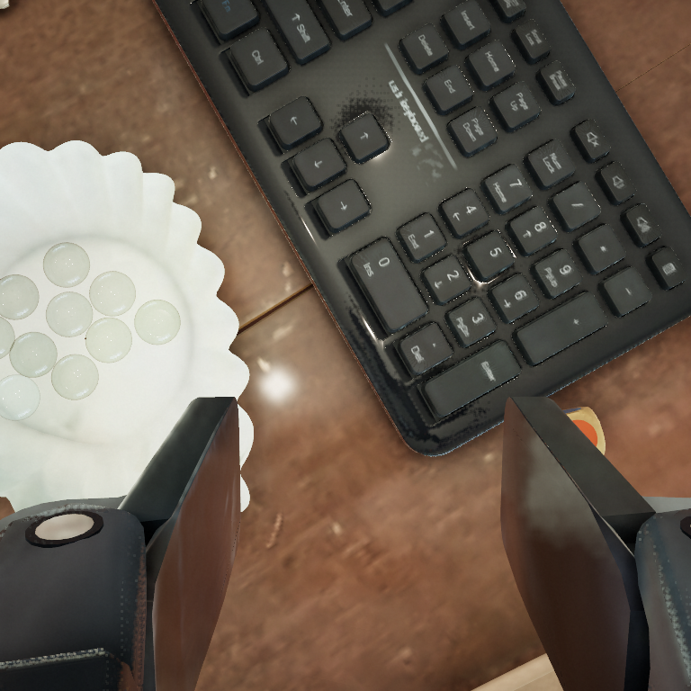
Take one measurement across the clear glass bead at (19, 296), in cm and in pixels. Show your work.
Physical size ≈ 1.8 cm
Edges: (19, 274), (19, 319)
Apparent size = 319 - 274 = 45 px
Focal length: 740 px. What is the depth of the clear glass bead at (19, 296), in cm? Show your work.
Depth = focal length * physical size / apparent size = 740 * 1.8 / 45 = 29.6 cm
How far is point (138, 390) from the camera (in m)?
0.30
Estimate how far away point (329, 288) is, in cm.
28.9
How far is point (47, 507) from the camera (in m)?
0.07
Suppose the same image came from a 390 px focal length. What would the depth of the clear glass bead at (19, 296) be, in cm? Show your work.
Depth = focal length * physical size / apparent size = 390 * 1.8 / 45 = 15.6 cm
